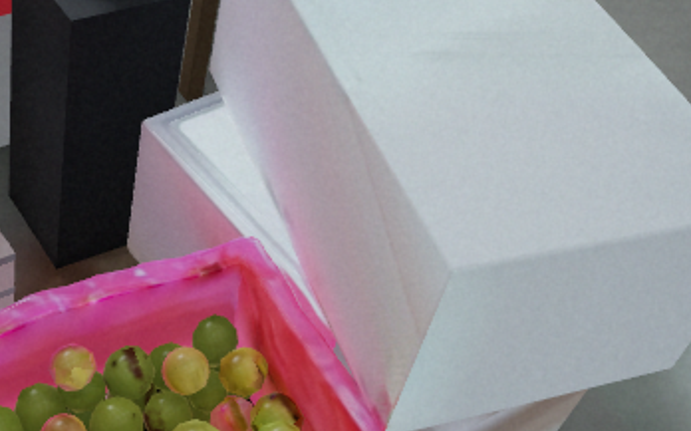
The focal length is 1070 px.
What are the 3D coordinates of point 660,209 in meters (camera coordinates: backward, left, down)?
(-0.724, -0.204, -0.004)

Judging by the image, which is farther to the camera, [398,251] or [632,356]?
[632,356]

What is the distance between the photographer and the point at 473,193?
695 millimetres

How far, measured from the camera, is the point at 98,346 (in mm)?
825

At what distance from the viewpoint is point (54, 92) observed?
1.115 m

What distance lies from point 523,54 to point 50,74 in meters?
0.534

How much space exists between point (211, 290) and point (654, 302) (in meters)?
0.332

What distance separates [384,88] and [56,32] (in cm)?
46.0

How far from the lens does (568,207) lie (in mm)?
706

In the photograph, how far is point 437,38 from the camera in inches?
31.77

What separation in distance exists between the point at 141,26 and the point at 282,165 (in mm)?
320

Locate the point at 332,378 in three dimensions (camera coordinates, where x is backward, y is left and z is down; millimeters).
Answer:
(-793, 10, 120)

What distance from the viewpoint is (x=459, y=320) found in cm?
69.0

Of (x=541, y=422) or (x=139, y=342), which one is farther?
(x=541, y=422)

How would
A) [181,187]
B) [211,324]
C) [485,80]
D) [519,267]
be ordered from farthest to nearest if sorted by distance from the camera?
[181,187] > [211,324] > [485,80] > [519,267]

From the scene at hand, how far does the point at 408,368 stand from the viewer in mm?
716

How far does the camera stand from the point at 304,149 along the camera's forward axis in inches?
32.17
